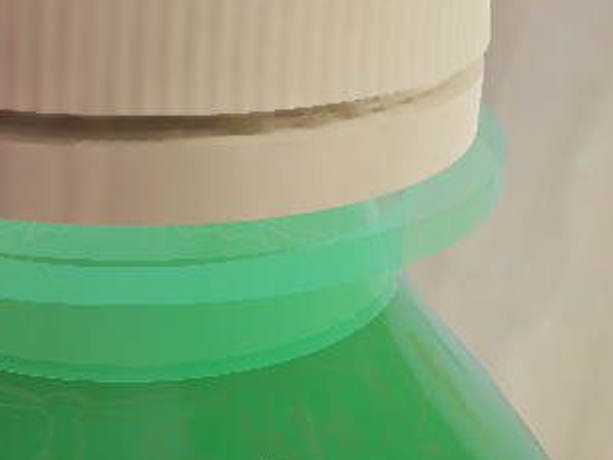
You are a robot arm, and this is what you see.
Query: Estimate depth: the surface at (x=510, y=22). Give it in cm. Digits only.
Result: 11.3
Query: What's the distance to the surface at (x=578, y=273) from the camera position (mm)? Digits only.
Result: 122
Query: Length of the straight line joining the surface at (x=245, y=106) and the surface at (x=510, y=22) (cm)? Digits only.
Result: 7.9
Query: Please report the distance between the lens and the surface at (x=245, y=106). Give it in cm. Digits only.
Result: 3.8
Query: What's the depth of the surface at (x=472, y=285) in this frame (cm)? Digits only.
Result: 12.4
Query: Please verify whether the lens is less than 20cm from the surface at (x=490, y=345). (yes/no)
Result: Yes.
